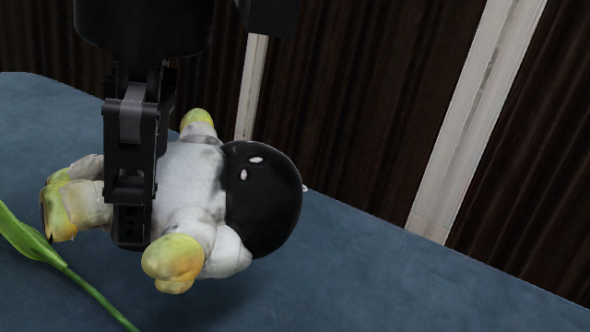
Q: How far is the tulip at pixel (x=20, y=242) from me, looking through this camera? Answer in a sentence.
A: The camera sees the tulip at pixel (x=20, y=242) at a depth of 36 centimeters.
Q: How much further from the camera does the spot at pixel (x=492, y=175) appear to be than the spot at pixel (x=510, y=28)? Answer in a sentence.
A: Compared with the spot at pixel (x=510, y=28), the spot at pixel (x=492, y=175) is farther from the lens by 10 centimeters.
Q: What's the camera depth reading for the spot at pixel (x=139, y=150)? Answer in a sentence.
A: In camera coordinates, the spot at pixel (x=139, y=150) has a depth of 23 centimeters.
Q: Say the depth of the spot at pixel (x=339, y=74). Answer in a sentence.
A: As far as I can tell, the spot at pixel (x=339, y=74) is 78 centimeters from the camera.
Q: How far does the spot at pixel (x=256, y=123) lie from the point of view of this shot? Answer in a sentence.
A: As far as I can tell, the spot at pixel (x=256, y=123) is 102 centimeters from the camera.
